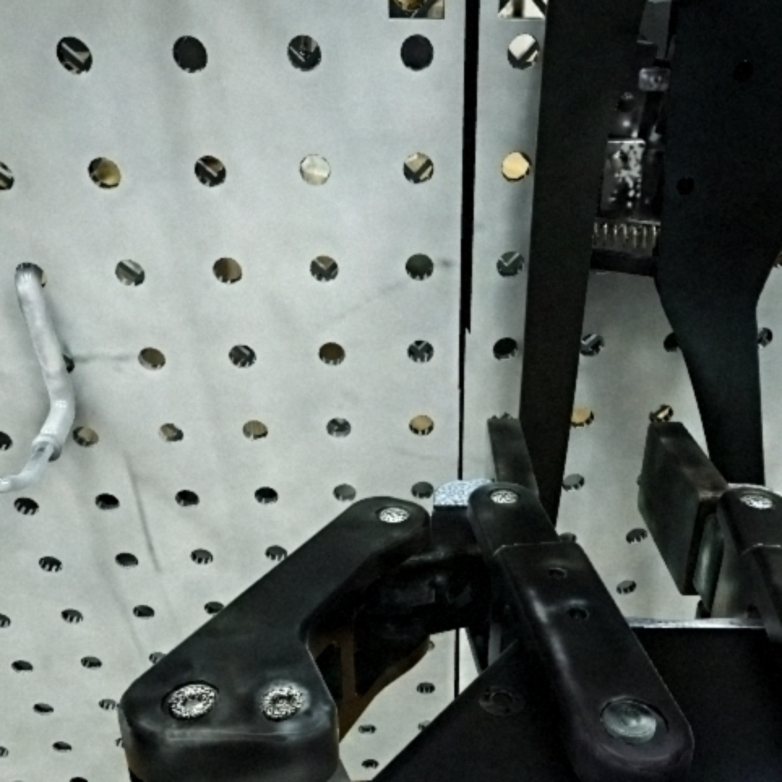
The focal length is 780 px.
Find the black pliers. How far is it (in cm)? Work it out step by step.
Pixel: (743, 138)
Endpoints: (529, 239), (778, 257)
Span in the image = √((778 − 529)² + (257 − 239)²) = 250 px
Real span ≈ 5.6 cm
Depth = focal length × real span ÷ span in the image = 780 × 5.6 ÷ 250 = 17.5 cm
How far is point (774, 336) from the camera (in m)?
0.231
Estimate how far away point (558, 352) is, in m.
0.191
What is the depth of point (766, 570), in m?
0.103
